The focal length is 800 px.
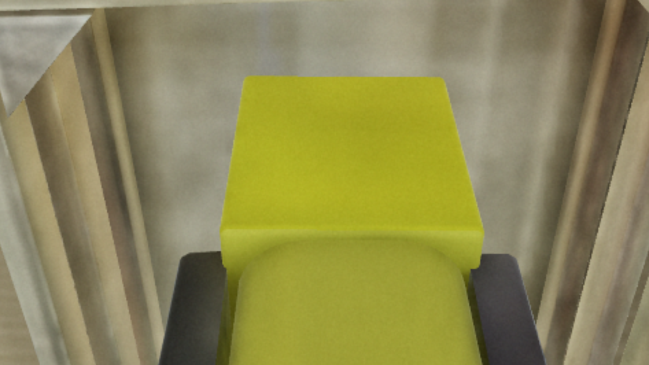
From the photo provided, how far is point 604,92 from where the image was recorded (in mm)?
159

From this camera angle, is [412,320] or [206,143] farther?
[206,143]

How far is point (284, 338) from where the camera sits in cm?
8.0

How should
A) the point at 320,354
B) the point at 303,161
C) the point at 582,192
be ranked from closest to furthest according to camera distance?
the point at 320,354 < the point at 303,161 < the point at 582,192

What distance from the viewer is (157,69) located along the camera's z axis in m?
0.17

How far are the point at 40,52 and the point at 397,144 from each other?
1.87 inches

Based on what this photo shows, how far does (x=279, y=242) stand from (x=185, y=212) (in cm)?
9.9

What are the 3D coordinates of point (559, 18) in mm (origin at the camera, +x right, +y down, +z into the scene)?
(46, -32, 159)

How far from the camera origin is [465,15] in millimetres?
159

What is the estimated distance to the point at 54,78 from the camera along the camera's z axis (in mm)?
129

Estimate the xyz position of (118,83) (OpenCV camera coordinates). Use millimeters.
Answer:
(-43, -21, 168)

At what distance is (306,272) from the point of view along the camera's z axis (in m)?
0.09

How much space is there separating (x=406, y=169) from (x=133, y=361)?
0.337ft

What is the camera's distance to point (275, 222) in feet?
0.30

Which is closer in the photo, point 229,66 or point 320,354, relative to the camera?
point 320,354

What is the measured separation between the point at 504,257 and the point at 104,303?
0.09 meters

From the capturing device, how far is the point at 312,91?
0.12 metres

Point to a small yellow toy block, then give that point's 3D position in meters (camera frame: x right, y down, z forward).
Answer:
(338, 206), at (0.002, 0.003, 0.096)
